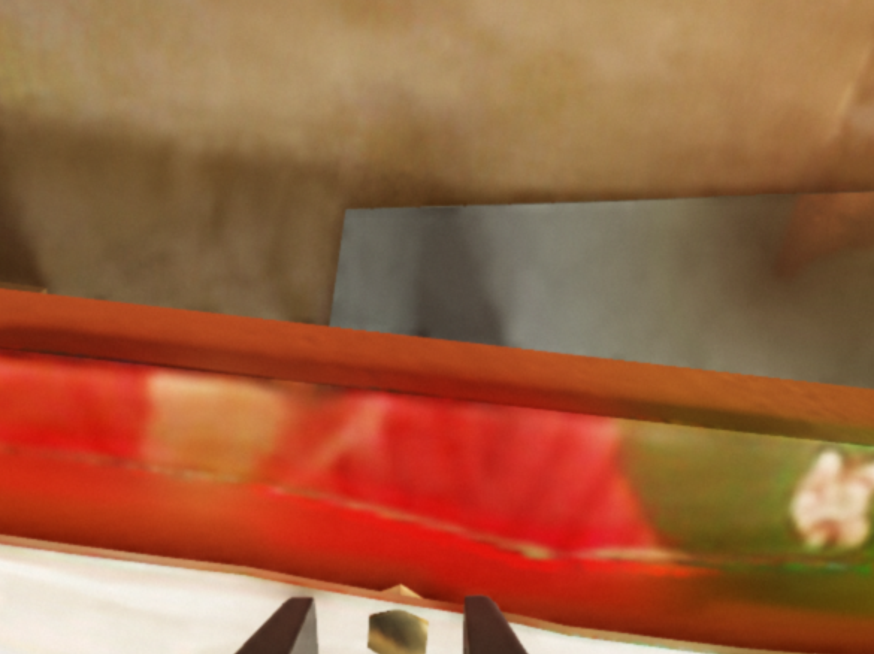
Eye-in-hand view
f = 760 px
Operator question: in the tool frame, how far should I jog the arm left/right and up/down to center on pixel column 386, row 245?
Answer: left 2.1 cm, then down 4.1 cm
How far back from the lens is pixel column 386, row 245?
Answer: 39.6 cm
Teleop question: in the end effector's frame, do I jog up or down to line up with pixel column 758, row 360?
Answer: down
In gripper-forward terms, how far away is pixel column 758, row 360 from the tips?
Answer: 30.9 cm
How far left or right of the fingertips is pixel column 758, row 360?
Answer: right 18.1 cm
